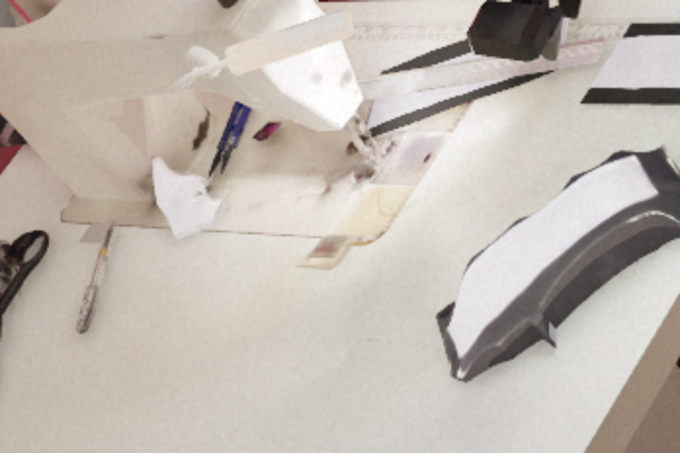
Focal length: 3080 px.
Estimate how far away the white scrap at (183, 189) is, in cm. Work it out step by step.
Actual size ≈ 5.0 cm
Endpoints: (157, 204), (204, 178)
Size in pixels = √((204 − 157)² + (204 − 178)²) = 54 px
Distance = focal length × actual size ÷ size in pixels = 3080 × 5.0 ÷ 54 = 285.2 cm
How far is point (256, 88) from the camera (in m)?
2.626
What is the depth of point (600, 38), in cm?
265.5
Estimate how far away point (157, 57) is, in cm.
266.1
